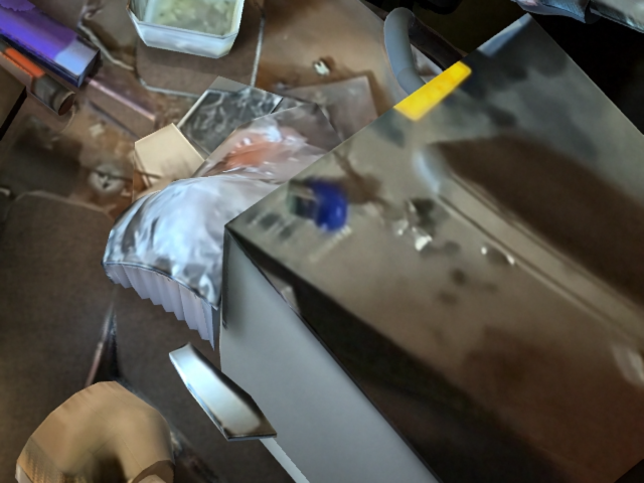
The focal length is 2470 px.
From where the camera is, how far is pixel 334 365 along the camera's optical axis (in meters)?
1.06

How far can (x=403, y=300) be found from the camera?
1.07 m

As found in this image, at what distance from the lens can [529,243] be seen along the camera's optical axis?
1090 mm

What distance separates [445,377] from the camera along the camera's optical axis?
41.54 inches

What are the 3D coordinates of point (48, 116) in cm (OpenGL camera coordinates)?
(-14.1, 6.5, -127.6)

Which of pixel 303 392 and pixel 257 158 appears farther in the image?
pixel 257 158

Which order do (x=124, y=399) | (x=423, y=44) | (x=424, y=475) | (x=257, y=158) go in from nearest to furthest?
(x=424, y=475) < (x=124, y=399) < (x=257, y=158) < (x=423, y=44)

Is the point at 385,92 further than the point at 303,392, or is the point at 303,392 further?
the point at 385,92

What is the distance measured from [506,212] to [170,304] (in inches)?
8.02

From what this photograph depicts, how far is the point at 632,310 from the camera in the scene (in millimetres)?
1079

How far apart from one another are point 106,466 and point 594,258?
0.788 feet

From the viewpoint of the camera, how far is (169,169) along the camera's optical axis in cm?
125.9

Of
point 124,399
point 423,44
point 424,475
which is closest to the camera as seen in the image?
point 424,475

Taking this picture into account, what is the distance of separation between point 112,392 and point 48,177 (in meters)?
0.16

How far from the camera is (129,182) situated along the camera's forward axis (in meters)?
1.26

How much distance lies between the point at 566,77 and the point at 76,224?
10.70 inches

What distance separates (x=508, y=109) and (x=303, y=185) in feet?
0.34

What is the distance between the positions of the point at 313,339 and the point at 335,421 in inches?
1.98

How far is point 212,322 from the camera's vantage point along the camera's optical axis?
1.18 m

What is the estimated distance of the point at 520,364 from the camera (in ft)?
3.48

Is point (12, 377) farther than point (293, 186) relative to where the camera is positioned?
Yes

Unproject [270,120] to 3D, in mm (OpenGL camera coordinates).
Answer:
(-26, 62, -1260)

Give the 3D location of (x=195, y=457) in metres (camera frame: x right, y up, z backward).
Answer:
(-0.061, -0.105, -1.198)
